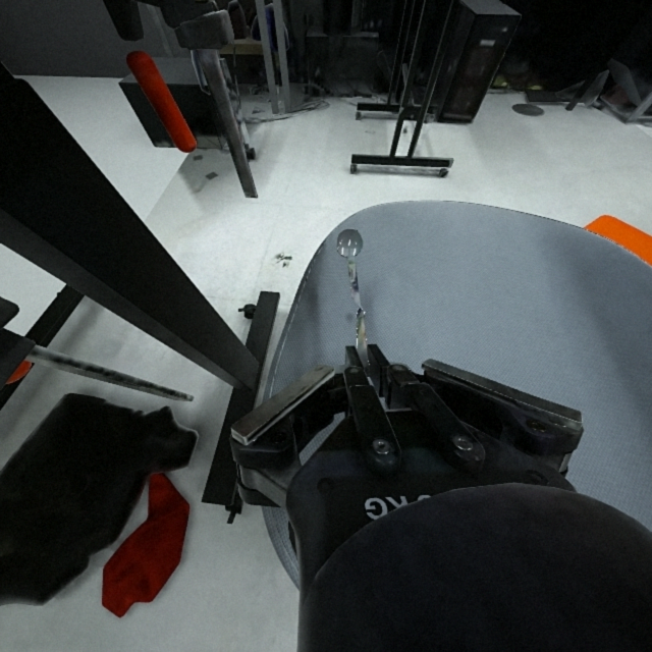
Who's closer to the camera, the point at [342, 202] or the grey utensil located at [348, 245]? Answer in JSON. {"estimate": "grey utensil located at [348, 245]"}
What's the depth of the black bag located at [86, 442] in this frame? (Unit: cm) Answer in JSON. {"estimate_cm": 60.0}
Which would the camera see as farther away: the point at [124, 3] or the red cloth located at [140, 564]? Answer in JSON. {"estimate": "red cloth located at [140, 564]"}
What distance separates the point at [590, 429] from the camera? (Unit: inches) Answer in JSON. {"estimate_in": 7.5}
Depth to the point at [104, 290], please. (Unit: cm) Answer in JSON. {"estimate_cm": 22.3}
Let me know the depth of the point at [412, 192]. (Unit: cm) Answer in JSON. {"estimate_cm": 126.4}
